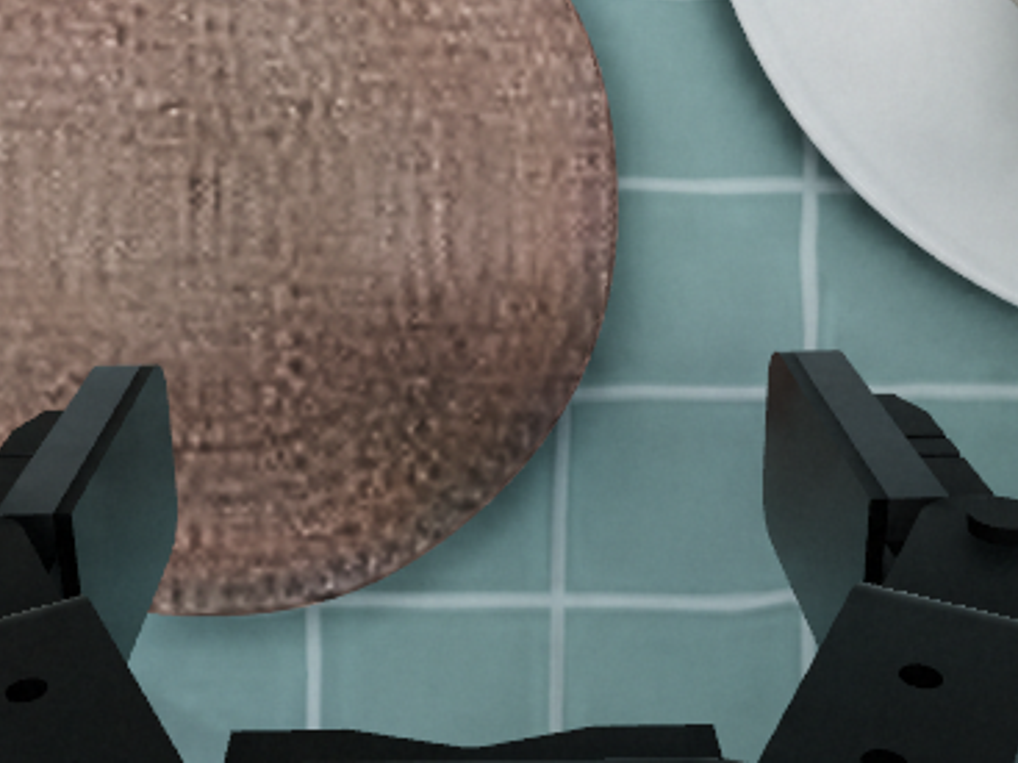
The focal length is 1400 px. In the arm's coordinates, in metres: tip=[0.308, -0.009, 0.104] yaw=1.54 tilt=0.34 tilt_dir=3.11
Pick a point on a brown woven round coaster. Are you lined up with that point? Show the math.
Brown woven round coaster: at (270, 184)
Spot straight below the gripper: (466, 384)
Gap right in the picture ~ -0.035 m
Gap up in the picture ~ 0.038 m
Picture right, in the arm's axes = (cos(yaw), sin(yaw)) = (cos(1.54), sin(1.54)) = (0.031, 1.000)
Picture up, in the arm's axes = (-sin(yaw), cos(yaw)) = (-1.000, 0.031)
Move = gap right * picture right + gap up * picture up = -0.035 * (0.031, 1.000) + 0.038 * (-1.000, 0.031) = (-0.039, -0.034) m
New position = tip + move = (0.308, -0.009) + (-0.039, -0.034) = (0.269, -0.043) m
Length of the move = sqrt((-0.039)**2 + (-0.034)**2) = 0.052 m
Lined up (within 0.02 m)? 0.052 >= 0.02, so no
